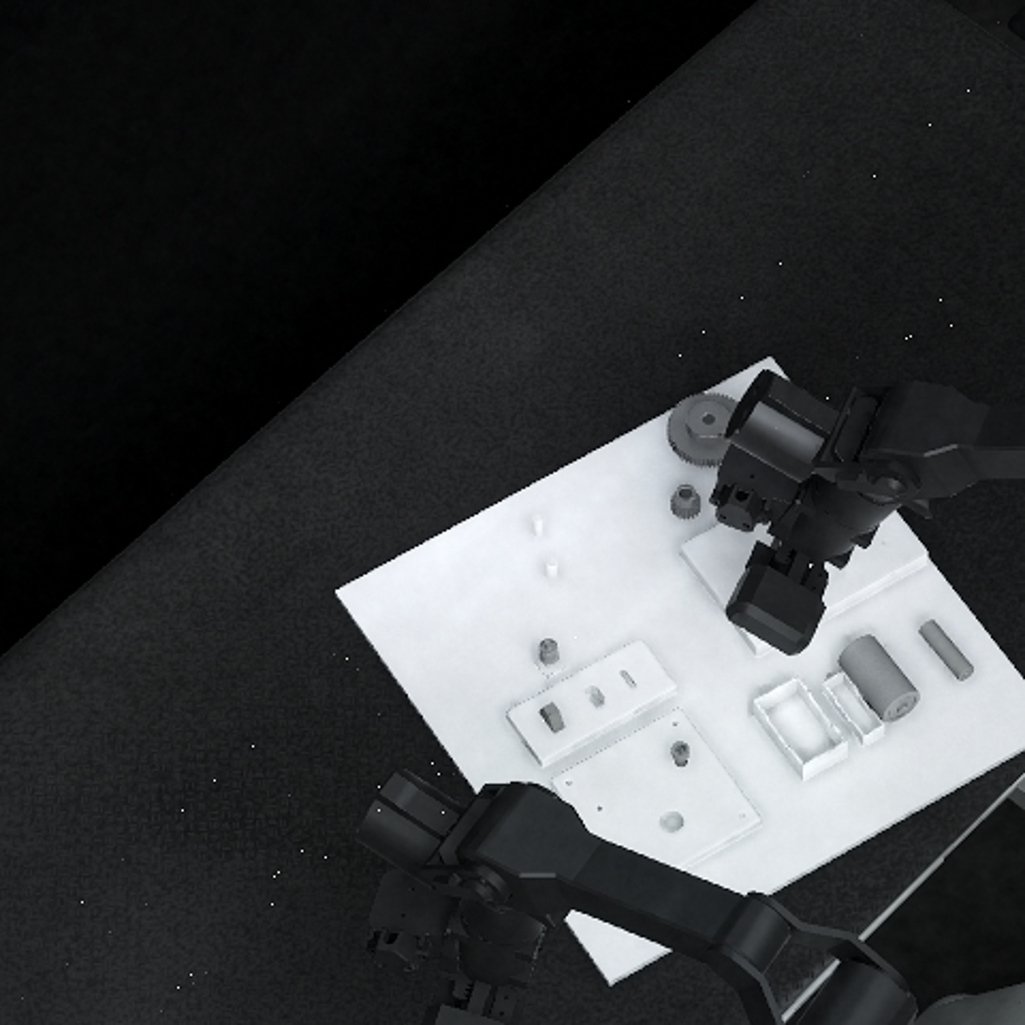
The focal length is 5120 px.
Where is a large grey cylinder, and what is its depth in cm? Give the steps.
Location: (872, 660)
Endpoints: (850, 643), (907, 714)
Span in pixels = √((907 - 850)² + (714 - 643)²) = 91 px
Real span ≈ 6.6 cm
Distance = focal length × real span / span in pixels = 5120 × 6.6 / 91 = 371.3 cm
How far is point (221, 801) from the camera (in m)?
3.703
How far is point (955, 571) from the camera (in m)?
3.773
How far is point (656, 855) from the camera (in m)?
3.643
